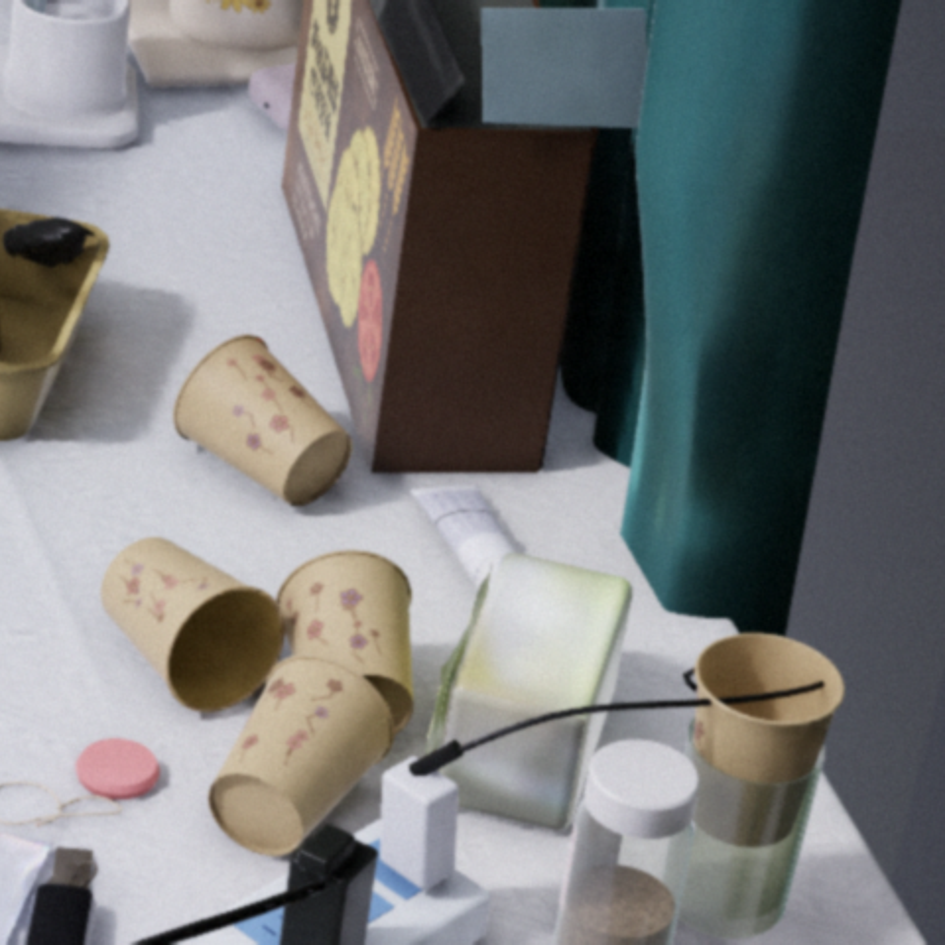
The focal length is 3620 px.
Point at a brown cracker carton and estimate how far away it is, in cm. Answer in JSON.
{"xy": [384, 97], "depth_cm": 201.1}
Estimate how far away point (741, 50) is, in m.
1.806
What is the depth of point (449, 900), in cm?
170.8
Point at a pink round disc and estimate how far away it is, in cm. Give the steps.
Pixel: (138, 774)
Edge pixels: (75, 768), (158, 768)
Apparent span = 158 - 75 = 83 px
Physical span: about 4.1 cm
Distance from the camera = focal length * physical span / apparent span = 3620 * 4.1 / 83 = 178.8 cm
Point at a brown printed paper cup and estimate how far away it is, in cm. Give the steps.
Pixel: (290, 741)
Edge pixels: (218, 826), (363, 677)
Apparent span = sqrt((363 - 218)^2 + (826 - 677)^2) = 208 px
Physical span: about 10.1 cm
Distance from the camera = focal length * physical span / apparent span = 3620 * 10.1 / 208 = 175.8 cm
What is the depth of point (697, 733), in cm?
171.3
